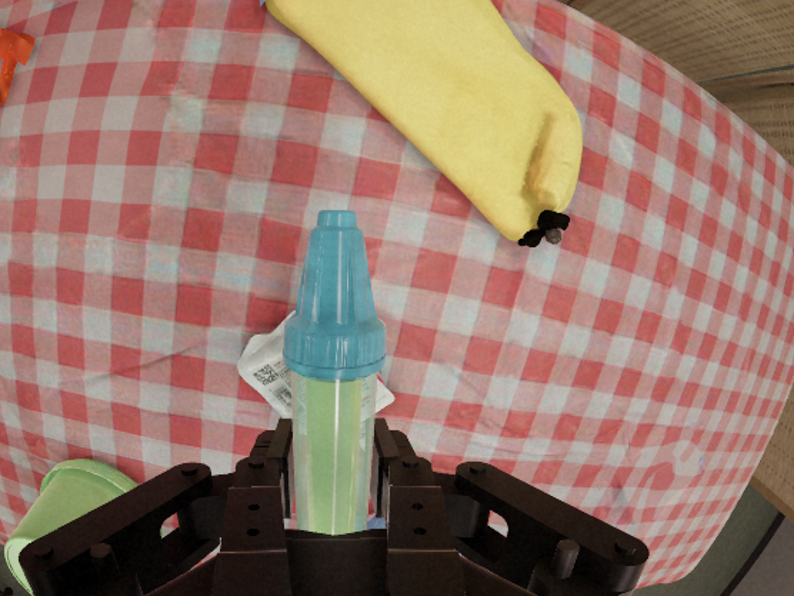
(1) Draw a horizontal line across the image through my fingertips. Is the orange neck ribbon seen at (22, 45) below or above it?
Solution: Above
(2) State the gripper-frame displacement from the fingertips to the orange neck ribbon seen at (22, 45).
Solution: Left by 28.1 centimeters, up by 29.1 centimeters, forward by 13.2 centimeters
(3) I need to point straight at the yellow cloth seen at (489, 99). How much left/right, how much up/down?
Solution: Right by 11.6 centimeters, up by 19.7 centimeters
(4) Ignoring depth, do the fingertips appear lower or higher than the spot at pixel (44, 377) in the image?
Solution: Lower
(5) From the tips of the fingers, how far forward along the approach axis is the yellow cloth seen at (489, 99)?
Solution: 13.5 centimeters
